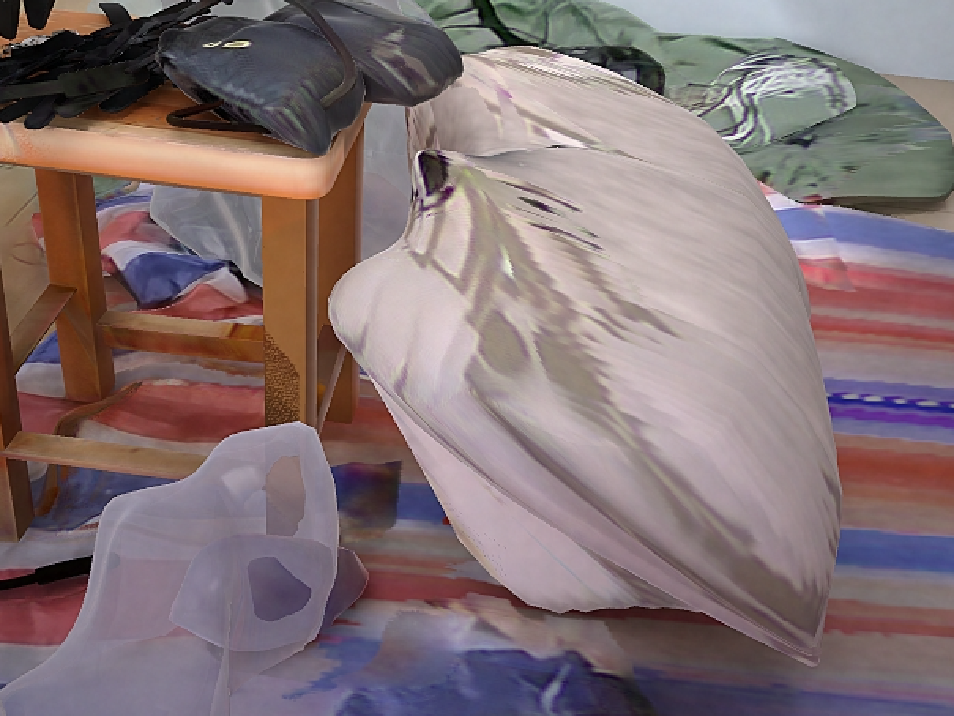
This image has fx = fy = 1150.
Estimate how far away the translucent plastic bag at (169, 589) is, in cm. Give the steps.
Physical size: about 16.4 cm
Opposite edges: (120, 495), (230, 703)
Size in the image = sqrt((230 - 120)^2 + (703 - 495)^2) = 235 px
Depth = focal length * physical size / size in the image = 1150 * 16.4 / 235 = 80.3 cm
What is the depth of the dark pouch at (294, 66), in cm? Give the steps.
Physical size: about 20.1 cm
Opposite edges: (159, 40), (438, 95)
Size in the image = sqrt((438 - 159)^2 + (95 - 40)^2) = 284 px
Depth = focal length * physical size / size in the image = 1150 * 20.1 / 284 = 81.4 cm
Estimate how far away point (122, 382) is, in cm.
115.9
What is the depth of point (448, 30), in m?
1.986
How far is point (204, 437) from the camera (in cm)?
110.4
